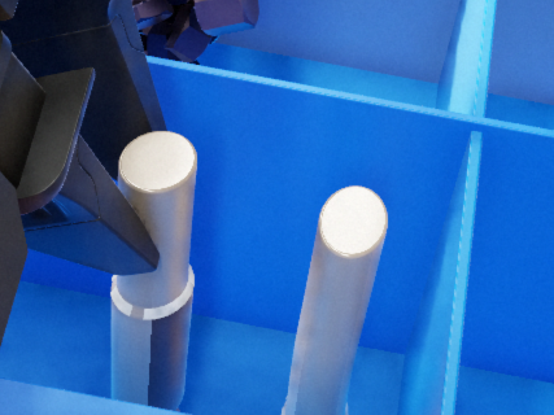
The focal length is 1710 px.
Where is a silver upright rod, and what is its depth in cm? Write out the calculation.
Location: (328, 357)
Edges: (303, 296), (366, 309)
Span in pixels = √((366 - 303)² + (309 - 296)²) = 64 px
Physical span ≈ 1.5 cm
Distance from the camera = focal length × physical span / span in pixels = 1710 × 1.5 / 64 = 40.1 cm
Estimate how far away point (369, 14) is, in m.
0.54
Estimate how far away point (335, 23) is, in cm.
54.8
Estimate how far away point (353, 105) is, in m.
0.41
